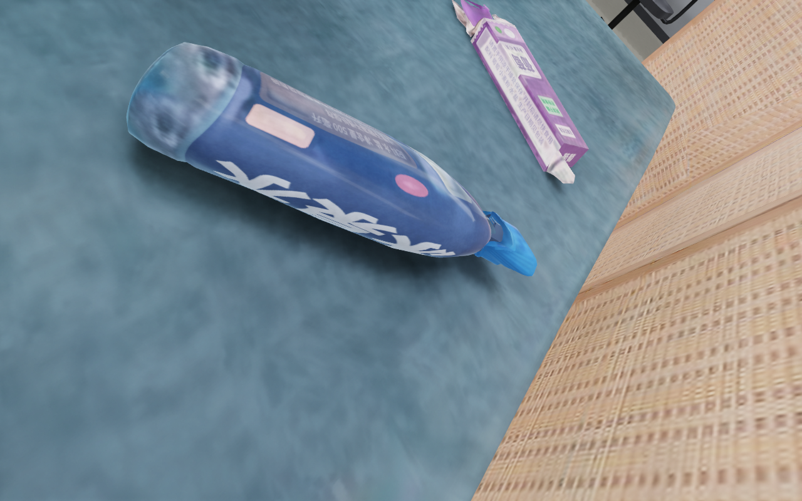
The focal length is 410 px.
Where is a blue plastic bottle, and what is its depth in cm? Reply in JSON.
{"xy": [263, 116], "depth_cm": 20.2}
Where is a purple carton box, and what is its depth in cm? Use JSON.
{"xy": [504, 41], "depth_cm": 49.1}
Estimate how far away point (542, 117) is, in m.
0.456
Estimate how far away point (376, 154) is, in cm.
22.9
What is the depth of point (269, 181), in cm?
20.6
